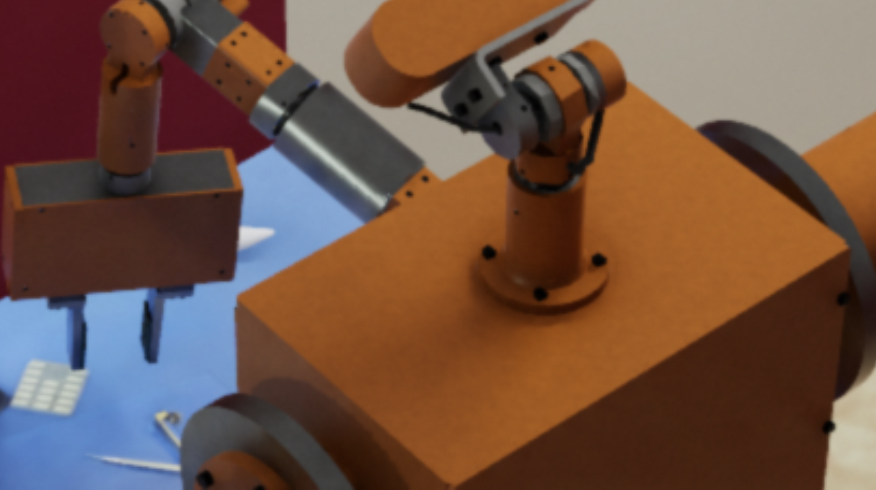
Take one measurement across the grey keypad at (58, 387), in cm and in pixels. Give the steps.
Physical size ~ 4.3 cm
Edges: (21, 382), (79, 391)
Apparent size = sqrt((79 - 21)**2 + (391 - 382)**2) = 59 px
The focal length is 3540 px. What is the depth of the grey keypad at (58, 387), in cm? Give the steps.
Depth = focal length * physical size / apparent size = 3540 * 4.3 / 59 = 258.0 cm
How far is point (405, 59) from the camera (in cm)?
169.1
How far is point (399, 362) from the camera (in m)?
1.75
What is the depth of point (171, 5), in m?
2.33
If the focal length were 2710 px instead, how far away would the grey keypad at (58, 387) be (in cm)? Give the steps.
Depth = focal length * physical size / apparent size = 2710 * 4.3 / 59 = 197.5 cm
